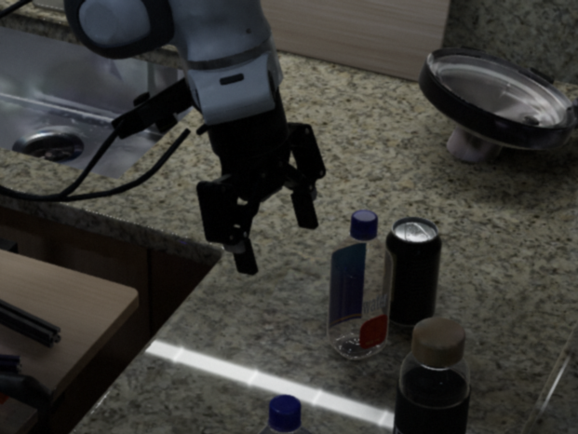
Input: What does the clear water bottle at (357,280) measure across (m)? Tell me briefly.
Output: The breadth of the clear water bottle at (357,280) is about 0.07 m.
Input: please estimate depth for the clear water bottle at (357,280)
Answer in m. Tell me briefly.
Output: The z-distance from the camera to the clear water bottle at (357,280) is 1.74 m.
